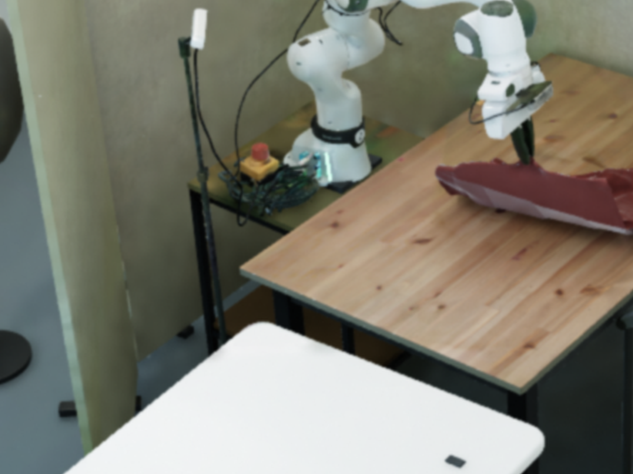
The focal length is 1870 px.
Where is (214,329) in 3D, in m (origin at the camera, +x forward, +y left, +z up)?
(4.886, 0.265, -0.241)

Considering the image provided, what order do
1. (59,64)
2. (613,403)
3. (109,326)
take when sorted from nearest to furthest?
(59,64) < (109,326) < (613,403)

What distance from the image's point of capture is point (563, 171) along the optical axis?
14.024ft

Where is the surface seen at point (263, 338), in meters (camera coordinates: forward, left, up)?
(3.780, 0.108, -0.204)

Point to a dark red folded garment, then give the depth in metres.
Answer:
(535, 185), 3.938 metres

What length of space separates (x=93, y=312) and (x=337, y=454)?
89.6cm

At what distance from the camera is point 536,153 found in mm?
4352

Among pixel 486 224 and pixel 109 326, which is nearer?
pixel 486 224

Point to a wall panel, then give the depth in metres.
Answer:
[103,409], 4.194 metres

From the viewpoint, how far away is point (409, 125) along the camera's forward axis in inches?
206.03

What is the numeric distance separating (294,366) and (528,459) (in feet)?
1.744

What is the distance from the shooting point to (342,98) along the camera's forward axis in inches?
176.10

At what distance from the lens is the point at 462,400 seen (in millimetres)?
3565

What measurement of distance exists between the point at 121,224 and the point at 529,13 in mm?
1363

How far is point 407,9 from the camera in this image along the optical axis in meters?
5.035

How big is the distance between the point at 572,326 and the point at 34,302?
6.585 ft

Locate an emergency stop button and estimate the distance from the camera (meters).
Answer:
[264, 165], 4.579 meters

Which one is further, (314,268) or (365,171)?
(365,171)

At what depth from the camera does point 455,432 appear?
3489 millimetres

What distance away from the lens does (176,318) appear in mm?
5050
